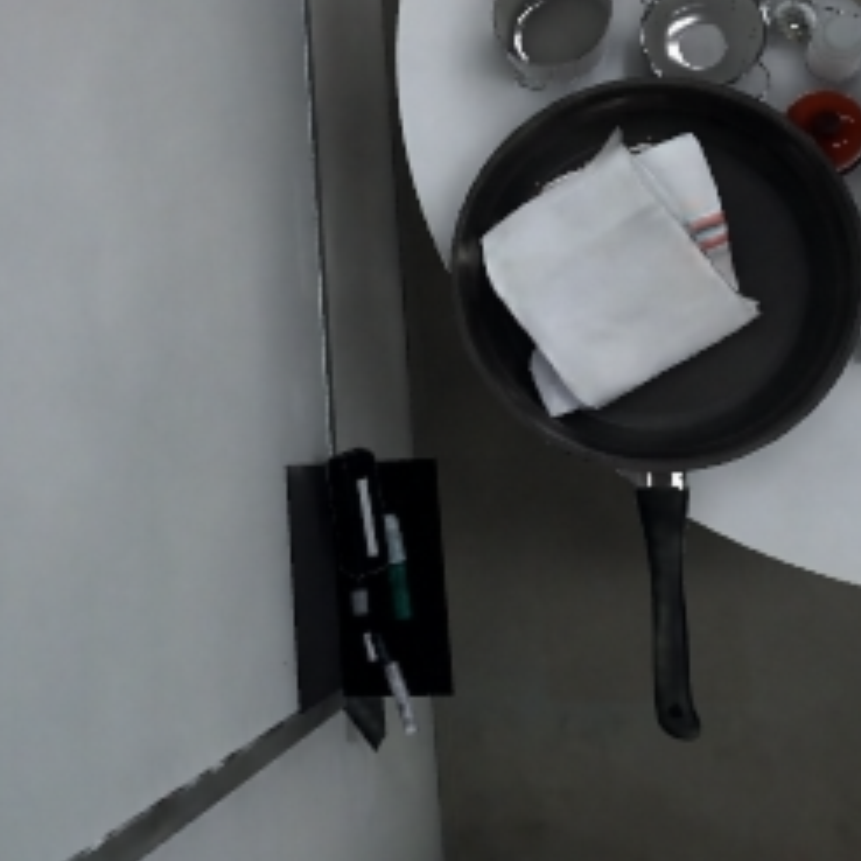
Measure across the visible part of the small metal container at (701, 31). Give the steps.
Actual size ≈ 10.0 cm
Endpoints: (640, 31), (770, 31)
Apparent size = 770 - 640 = 130 px
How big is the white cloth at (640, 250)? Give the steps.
Actual size ≈ 17.4 cm
Endpoints: (513, 314), (720, 211)
Apparent size = sqrt((720 - 513)^2 + (314 - 211)^2) = 231 px
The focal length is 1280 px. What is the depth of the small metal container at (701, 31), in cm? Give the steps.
Depth = focal length * actual size / apparent size = 1280 * 10.0 / 130 = 98.5 cm
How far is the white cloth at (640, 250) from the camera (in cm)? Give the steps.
Depth = focal length * actual size / apparent size = 1280 * 17.4 / 231 = 96.4 cm
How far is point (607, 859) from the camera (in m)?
1.658
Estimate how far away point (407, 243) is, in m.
1.805
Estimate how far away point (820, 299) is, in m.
1.002
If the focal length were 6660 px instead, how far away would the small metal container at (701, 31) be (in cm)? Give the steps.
Depth = focal length * actual size / apparent size = 6660 * 10.0 / 130 = 512.3 cm
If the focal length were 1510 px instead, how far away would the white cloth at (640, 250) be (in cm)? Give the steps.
Depth = focal length * actual size / apparent size = 1510 * 17.4 / 231 = 113.7 cm
